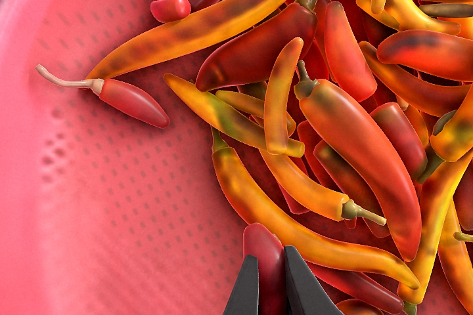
Straight-line range from the fingertips to the red chili @ column 420, row 42: 4 inches.
The separation between the fingertips and the orange chili @ column 205, row 21 measures 4 inches.
